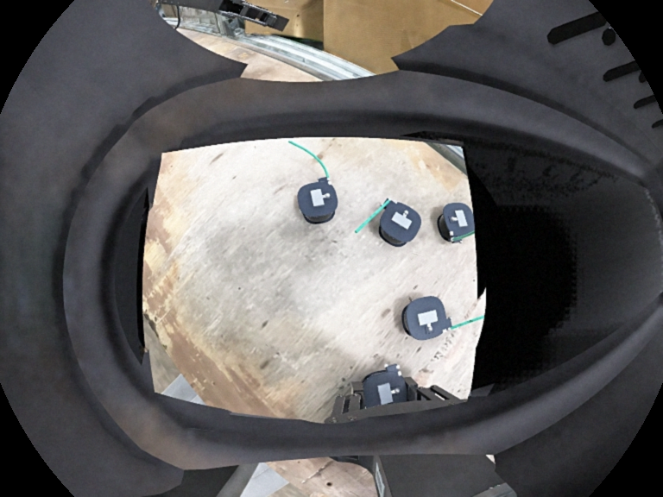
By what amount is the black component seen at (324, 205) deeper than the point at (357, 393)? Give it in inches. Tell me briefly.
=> About 2.3 inches.
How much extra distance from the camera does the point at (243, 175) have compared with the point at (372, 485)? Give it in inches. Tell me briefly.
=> 3.8 inches.
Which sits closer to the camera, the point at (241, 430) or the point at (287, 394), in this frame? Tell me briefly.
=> It's the point at (241, 430).
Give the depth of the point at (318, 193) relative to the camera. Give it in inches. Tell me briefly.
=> About 8.4 inches from the camera.
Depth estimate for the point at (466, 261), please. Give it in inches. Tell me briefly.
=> Estimated at 8.7 inches.
